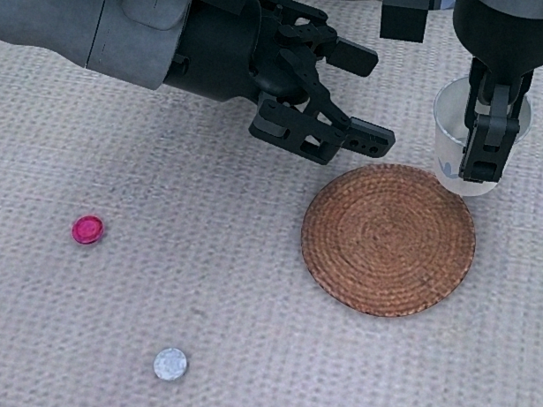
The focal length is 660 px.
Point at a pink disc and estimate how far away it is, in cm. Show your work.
Position in the image: (84, 231)
Opposite edges: (76, 241), (98, 219)
Span in the image = sqrt((98 - 76)^2 + (241 - 219)^2) = 31 px
Physical span: about 2.9 cm
Distance = focal length * physical span / span in the image = 660 * 2.9 / 31 = 61.7 cm
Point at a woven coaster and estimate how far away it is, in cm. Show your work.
Position in the image: (388, 252)
Opposite edges: (324, 186), (451, 292)
Span in the image = sqrt((451 - 324)^2 + (292 - 186)^2) = 165 px
Physical span: about 15.6 cm
Distance = focal length * physical span / span in the image = 660 * 15.6 / 165 = 62.4 cm
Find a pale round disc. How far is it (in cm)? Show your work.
Position in the image: (176, 366)
Opposite edges: (158, 376), (182, 352)
Span in the image = sqrt((182 - 158)^2 + (376 - 352)^2) = 34 px
Physical span: about 2.8 cm
Distance = focal length * physical span / span in the image = 660 * 2.8 / 34 = 54.4 cm
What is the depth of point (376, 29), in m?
0.72
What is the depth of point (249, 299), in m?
0.58
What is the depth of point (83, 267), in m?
0.60
